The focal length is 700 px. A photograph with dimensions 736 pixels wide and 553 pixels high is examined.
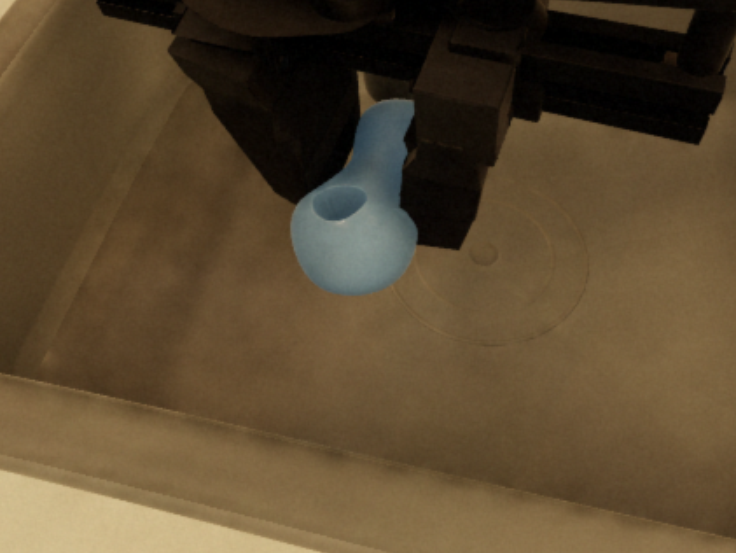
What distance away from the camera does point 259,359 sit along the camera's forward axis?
7.31 inches

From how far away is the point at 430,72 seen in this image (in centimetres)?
9.2

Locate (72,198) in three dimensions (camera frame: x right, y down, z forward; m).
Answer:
(-0.081, -0.022, 0.189)

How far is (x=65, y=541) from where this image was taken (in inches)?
4.04

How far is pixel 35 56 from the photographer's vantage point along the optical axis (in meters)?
0.157

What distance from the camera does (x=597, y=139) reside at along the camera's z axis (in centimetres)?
21.9

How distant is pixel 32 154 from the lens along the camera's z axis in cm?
16.5

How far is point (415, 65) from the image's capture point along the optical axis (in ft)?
0.337

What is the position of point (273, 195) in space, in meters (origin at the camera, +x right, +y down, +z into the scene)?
(-0.029, -0.026, 0.214)

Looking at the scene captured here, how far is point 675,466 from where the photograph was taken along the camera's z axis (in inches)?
6.58

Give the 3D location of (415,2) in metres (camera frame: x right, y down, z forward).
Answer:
(0.007, -0.040, 0.100)

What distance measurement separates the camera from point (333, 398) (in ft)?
0.588
